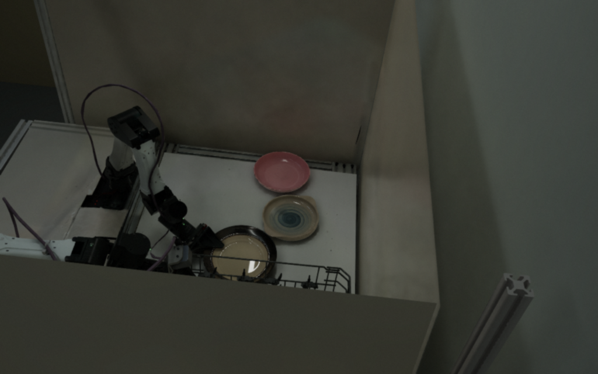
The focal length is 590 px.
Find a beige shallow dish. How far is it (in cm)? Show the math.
Pixel: (301, 215)
Opposite edges: (262, 217), (318, 217)
Apparent span = 318 - 262 = 56 px
Physical span ≈ 18.7 cm
Depth = focal length * physical span / apparent span = 590 * 18.7 / 56 = 197.0 cm
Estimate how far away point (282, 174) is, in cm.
209.8
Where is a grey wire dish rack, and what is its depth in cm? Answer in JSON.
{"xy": [306, 284], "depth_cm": 167.8}
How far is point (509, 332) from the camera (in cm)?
70.7
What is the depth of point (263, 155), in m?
2.122
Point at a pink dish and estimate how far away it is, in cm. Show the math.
Pixel: (295, 170)
Opposite edges: (253, 171), (310, 171)
Apparent span = 310 - 253 = 57 px
Physical span ≈ 20.1 cm
Depth = focal length * physical span / apparent span = 590 * 20.1 / 57 = 208.1 cm
